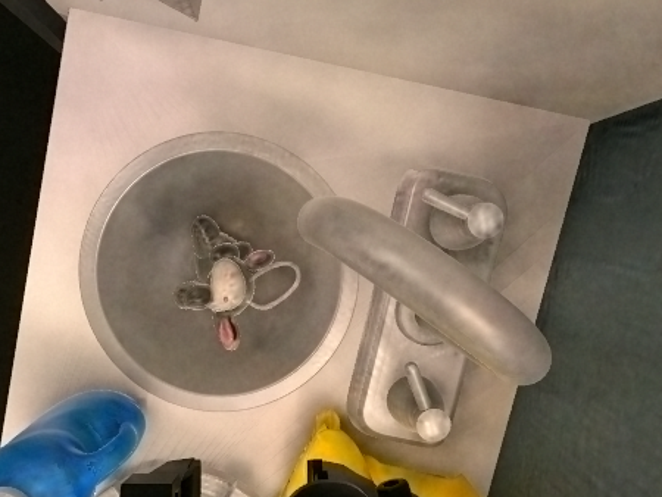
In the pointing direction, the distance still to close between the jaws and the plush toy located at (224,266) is 117 mm.
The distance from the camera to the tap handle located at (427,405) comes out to 258 mm.
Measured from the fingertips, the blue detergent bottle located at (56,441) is 102 mm away.
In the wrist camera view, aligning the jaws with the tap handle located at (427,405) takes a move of 81 mm to the right and 22 mm up.
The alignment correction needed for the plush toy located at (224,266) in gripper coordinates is 20 mm to the left and 96 mm up.
